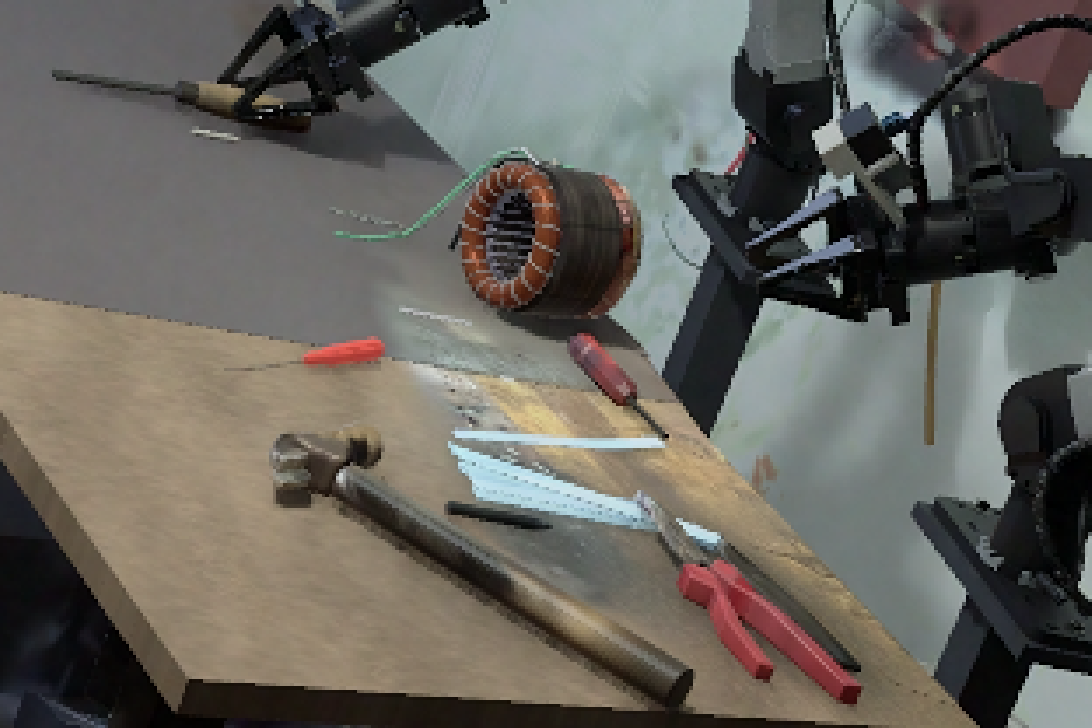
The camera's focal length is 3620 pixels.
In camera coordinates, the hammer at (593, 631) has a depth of 2.10 m.
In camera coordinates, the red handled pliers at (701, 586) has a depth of 2.25 m.
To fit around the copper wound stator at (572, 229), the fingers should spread 0.13 m.
